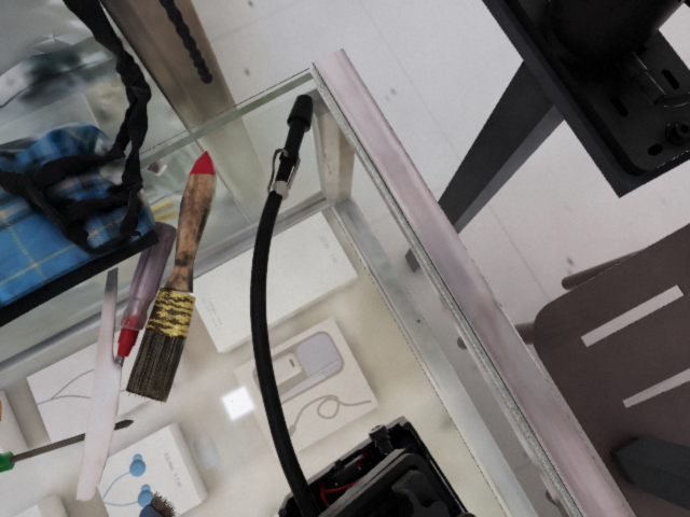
The distance between the camera and the blue brush at (151, 511) comes out to twenty-seven centimetres.
Looking through the camera, point (585, 396) is about fifty-eight centimetres away.
Comparing point (561, 228) and the blue plaid bag at (88, 191), the smaller distance from the camera belongs to the blue plaid bag at (88, 191).
